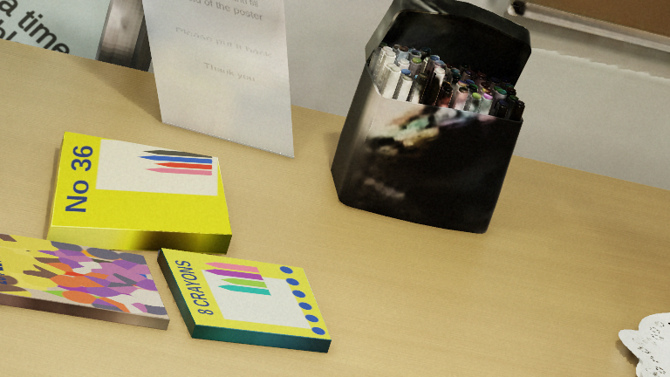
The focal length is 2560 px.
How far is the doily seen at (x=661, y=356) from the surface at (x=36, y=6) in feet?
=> 2.9
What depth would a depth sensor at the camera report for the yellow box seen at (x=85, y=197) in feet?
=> 9.0
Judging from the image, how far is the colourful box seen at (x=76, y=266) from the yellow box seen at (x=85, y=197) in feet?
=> 0.4
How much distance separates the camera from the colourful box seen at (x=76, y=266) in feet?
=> 8.7
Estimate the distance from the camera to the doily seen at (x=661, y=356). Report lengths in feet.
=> 9.3
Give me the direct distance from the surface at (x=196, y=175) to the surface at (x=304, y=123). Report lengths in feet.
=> 1.0
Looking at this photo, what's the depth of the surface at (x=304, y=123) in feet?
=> 10.3
